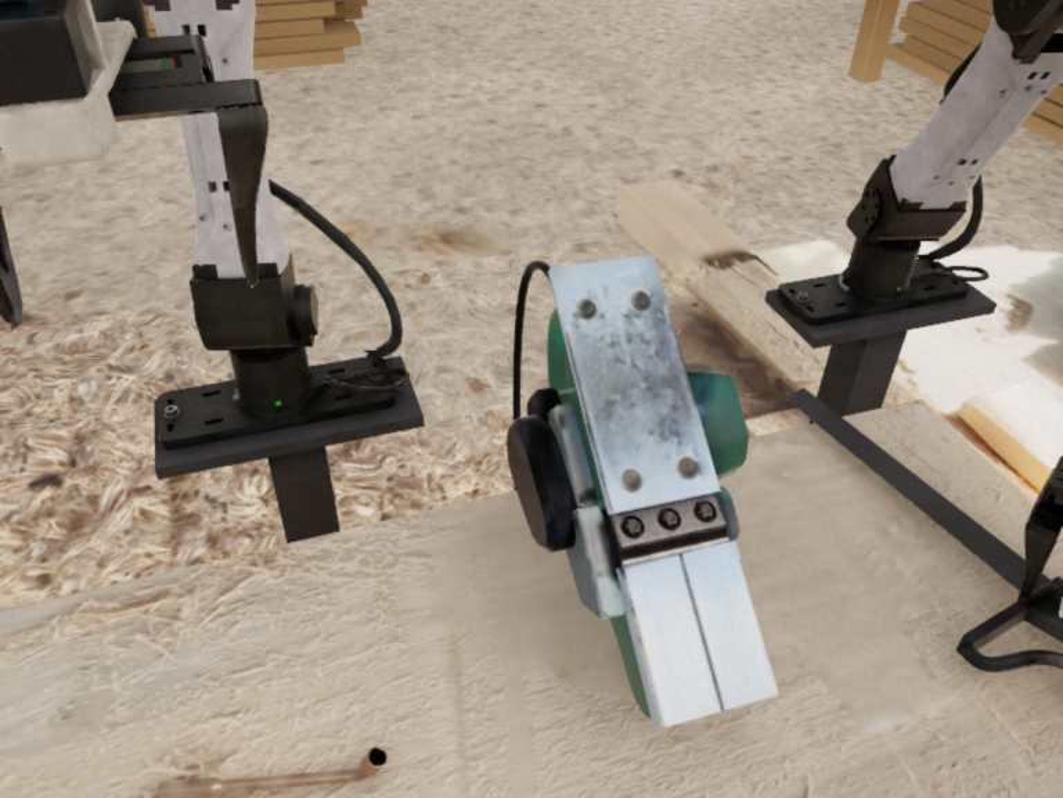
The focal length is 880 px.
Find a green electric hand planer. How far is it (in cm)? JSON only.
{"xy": [631, 532], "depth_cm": 52.1}
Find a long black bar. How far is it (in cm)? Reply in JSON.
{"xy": [897, 474], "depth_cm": 72.6}
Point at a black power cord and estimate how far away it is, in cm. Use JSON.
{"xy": [528, 272], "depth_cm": 71.7}
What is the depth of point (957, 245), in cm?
95.7
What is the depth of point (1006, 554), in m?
0.659
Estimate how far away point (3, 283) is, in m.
0.359
